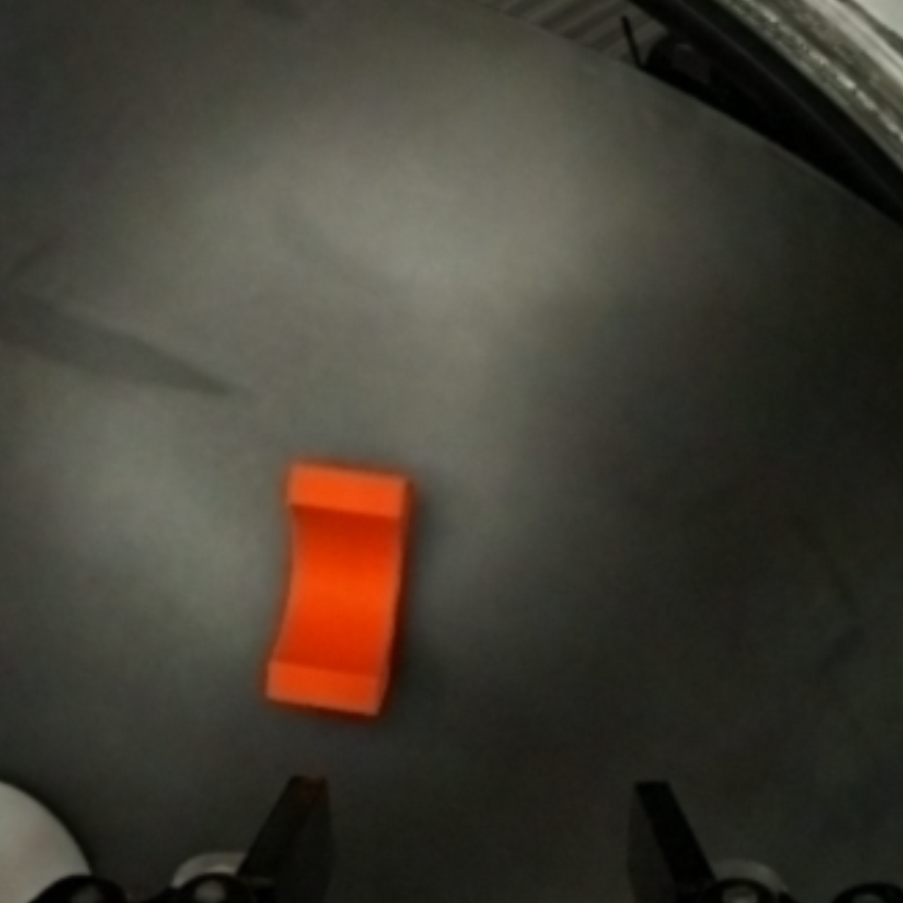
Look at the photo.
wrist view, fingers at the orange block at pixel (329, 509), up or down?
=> Up
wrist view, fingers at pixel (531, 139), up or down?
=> Up
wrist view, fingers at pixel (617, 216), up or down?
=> Up
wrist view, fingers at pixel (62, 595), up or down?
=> Up
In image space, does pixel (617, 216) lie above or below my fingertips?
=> Above
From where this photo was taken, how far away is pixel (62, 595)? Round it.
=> 8 inches
